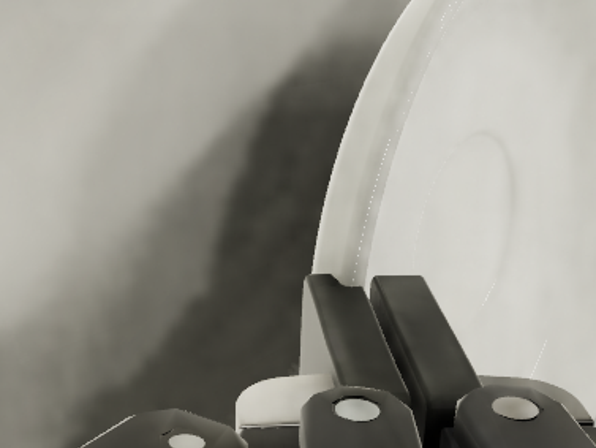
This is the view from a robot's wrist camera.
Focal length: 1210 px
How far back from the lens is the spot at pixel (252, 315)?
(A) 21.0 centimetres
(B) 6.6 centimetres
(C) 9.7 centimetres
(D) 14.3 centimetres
(A)
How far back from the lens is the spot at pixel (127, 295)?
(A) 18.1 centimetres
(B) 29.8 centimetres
(A)
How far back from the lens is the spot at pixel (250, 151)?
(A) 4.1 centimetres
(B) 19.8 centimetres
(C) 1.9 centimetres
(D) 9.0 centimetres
(B)
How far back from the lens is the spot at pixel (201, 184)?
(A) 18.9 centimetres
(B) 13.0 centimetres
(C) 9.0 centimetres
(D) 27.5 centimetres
(A)
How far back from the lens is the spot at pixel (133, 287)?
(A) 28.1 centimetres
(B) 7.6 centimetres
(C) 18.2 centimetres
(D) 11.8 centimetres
(C)
